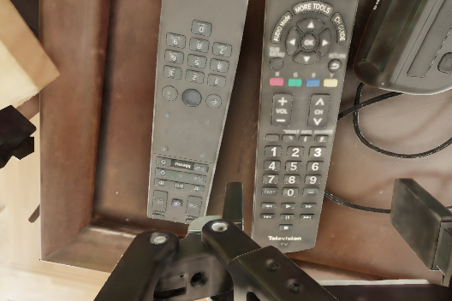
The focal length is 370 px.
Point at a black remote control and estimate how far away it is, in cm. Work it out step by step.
Pixel: (306, 134)
Opposite edges: (258, 116), (337, 121)
Apparent size = √((337 − 258)² + (121 − 116)²) = 79 px
True size ≈ 5.0 cm
Depth = focal length × true size ÷ apparent size = 370 × 5.0 ÷ 79 = 23.4 cm
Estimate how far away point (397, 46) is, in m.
0.192
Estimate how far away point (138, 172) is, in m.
0.279
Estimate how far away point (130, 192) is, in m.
0.289
